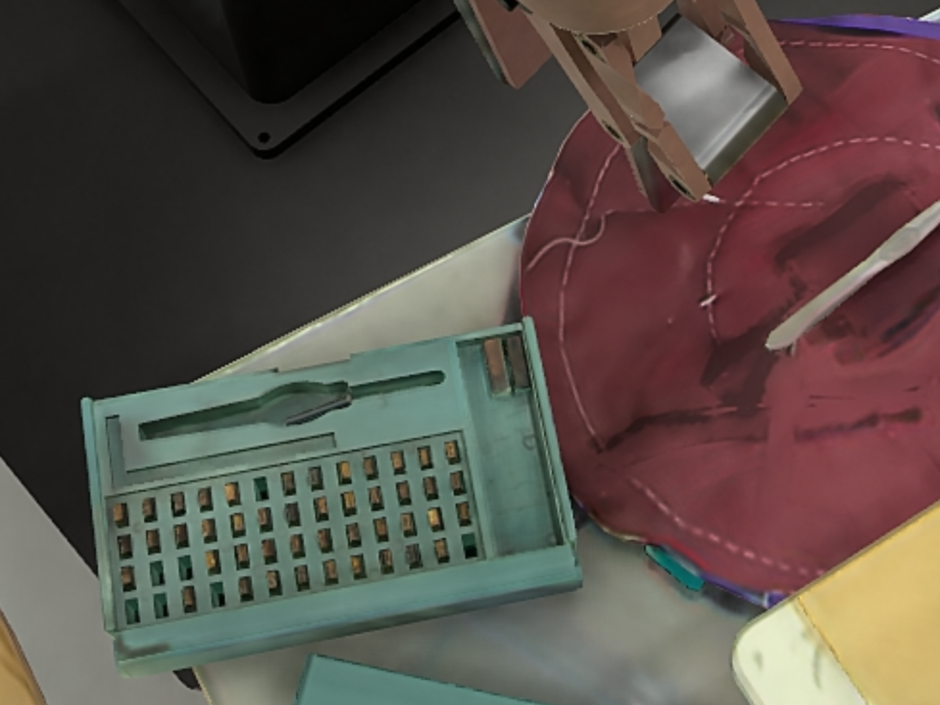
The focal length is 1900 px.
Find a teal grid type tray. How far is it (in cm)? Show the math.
Pixel: (527, 536)
Edges: (96, 540), (560, 455)
Size in the image = √((560 - 96)² + (540 - 455)²) = 472 px
Physical size ≈ 12.0 cm
Distance = focal length · physical size / size in the image = 1900 · 12.0 / 472 = 48.3 cm
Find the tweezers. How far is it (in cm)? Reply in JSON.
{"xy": [814, 310], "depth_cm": 50.9}
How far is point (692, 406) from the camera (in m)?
0.500
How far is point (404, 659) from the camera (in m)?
0.484
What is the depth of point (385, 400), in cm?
49.2
